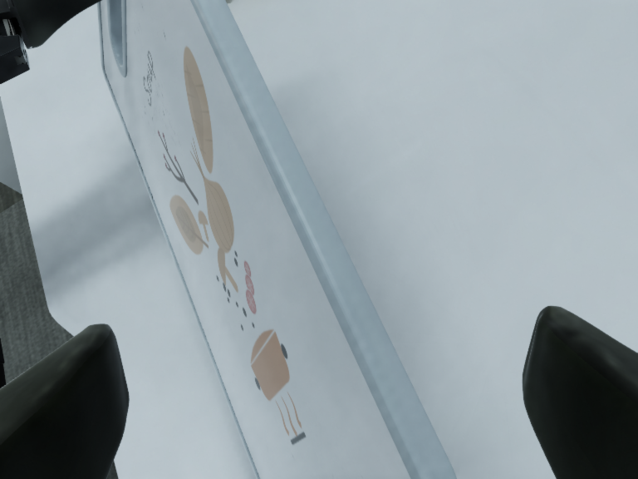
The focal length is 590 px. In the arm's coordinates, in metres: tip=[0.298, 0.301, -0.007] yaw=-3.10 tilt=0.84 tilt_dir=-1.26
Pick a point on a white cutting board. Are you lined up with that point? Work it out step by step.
White cutting board: pixel (227, 211)
Where the gripper would land if lowered vertically: (394, 398)
Error right in the image ≈ -0.080 m
Error up in the image ≈ 0.096 m
Image right, in the arm's axes = (cos(yaw), sin(yaw)) = (cos(-3.10), sin(-3.10)) = (-0.999, -0.042)
Image up, in the arm's axes = (-sin(yaw), cos(yaw)) = (0.042, -0.999)
Move = error right · image right + error up · image up = -0.080 · (-0.999, -0.042) + 0.096 · (0.042, -0.999) = (0.084, -0.093) m
Goal = tip + move = (0.298, 0.301) + (0.084, -0.093) = (0.382, 0.208) m
Distance to move = √(0.084² + (-0.093)²) = 0.125 m
Lined up (within 0.02 m)? 0.125 ≥ 0.02, so no
